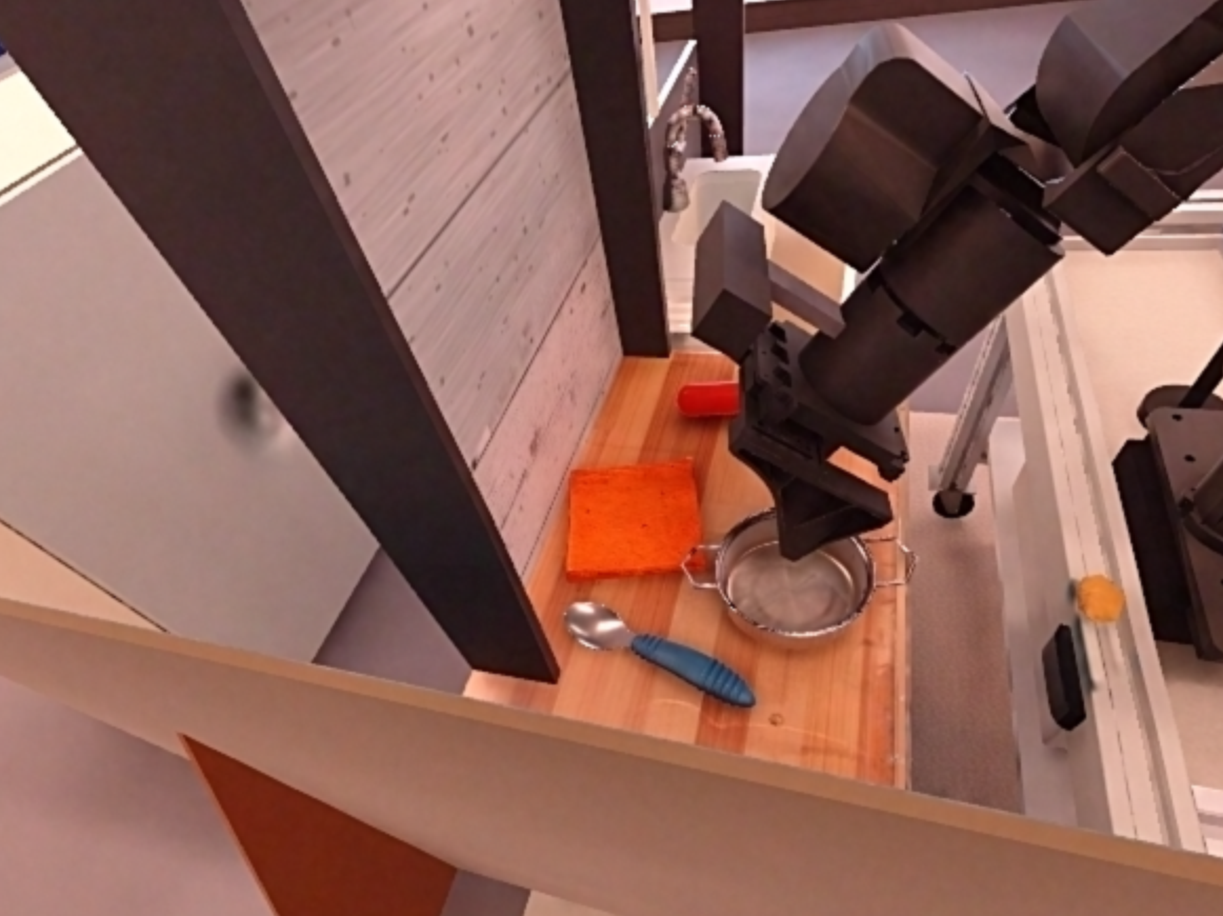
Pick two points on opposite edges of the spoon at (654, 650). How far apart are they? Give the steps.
True size ≈ 13.1 cm
Edges: (564, 614), (751, 690)
Apparent size = √((751 - 564)² + (690 - 614)²) = 202 px
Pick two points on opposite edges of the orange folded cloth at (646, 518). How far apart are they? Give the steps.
True size ≈ 9.5 cm
Edges: (568, 526), (698, 513)
Apparent size = √((698 - 568)² + (526 - 513)²) = 131 px
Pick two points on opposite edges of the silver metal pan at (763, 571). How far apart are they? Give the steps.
True size ≈ 11.4 cm
Edges: (686, 556), (869, 600)
Apparent size = √((869 - 686)² + (600 - 556)²) = 188 px
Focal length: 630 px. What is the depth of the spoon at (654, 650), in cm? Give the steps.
Depth = focal length × true size / apparent size = 630 × 13.1 / 202 = 40.9 cm
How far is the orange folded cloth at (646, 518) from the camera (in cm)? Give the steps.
Depth = focal length × true size / apparent size = 630 × 9.5 / 131 = 45.7 cm
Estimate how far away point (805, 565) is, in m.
0.42
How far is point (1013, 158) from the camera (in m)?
0.23
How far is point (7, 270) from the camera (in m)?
0.58
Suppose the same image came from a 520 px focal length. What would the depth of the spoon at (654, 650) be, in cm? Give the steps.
Depth = focal length × true size / apparent size = 520 × 13.1 / 202 = 33.7 cm
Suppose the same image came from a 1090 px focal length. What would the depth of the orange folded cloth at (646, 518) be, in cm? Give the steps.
Depth = focal length × true size / apparent size = 1090 × 9.5 / 131 = 79.0 cm
